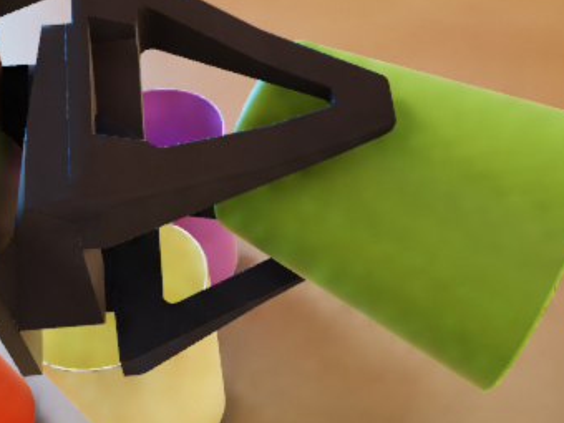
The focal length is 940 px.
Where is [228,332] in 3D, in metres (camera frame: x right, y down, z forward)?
(-0.026, 0.058, 0.448)

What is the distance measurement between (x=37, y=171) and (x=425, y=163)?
0.089 m

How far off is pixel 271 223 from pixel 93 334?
20.0 centimetres

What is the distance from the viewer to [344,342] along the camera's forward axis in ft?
1.418

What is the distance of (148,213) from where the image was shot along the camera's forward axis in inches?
7.86

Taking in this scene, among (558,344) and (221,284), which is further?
(558,344)

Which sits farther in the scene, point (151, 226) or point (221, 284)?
point (221, 284)

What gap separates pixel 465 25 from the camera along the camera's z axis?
0.595 metres

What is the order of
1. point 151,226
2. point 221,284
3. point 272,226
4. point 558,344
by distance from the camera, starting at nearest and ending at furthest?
point 151,226 → point 272,226 → point 221,284 → point 558,344

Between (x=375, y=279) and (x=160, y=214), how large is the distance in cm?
5.8

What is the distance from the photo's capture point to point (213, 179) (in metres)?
0.202

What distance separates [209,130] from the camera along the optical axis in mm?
452

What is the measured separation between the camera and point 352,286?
0.773 feet

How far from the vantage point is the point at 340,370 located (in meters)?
0.421

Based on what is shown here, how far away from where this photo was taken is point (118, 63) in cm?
21.3

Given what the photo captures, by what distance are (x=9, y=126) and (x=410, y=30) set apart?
40.2 centimetres

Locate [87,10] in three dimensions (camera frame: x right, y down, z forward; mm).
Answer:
(-42, -43, 207)
